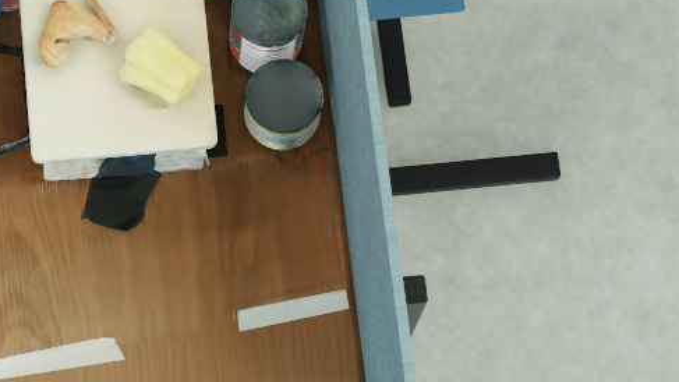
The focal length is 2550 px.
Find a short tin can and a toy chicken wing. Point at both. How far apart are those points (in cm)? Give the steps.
Short tin can: at (293, 113), depth ≈ 210.3 cm
Toy chicken wing: at (98, 25), depth ≈ 206.0 cm
Offset across the image ≈ 17.6 cm
Depth offset = 210.3 - 206.0 = 4.3 cm
Total distance = √(offset across the image² + depth offset²) = √(17.6² + 4.3²) = 18.1 cm
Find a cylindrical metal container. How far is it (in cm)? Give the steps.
Pixel: (271, 21)
Edge pixels: (231, 20), (305, 27)
Size in the image = √((305 - 231)² + (27 - 20)²) = 74 px
Real size ≈ 6.1 cm
Distance from the camera = focal length · real size / size in the image = 2550 · 6.1 / 74 = 210.2 cm
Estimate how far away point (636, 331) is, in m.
2.76
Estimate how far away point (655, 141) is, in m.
2.83
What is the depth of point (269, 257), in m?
2.12
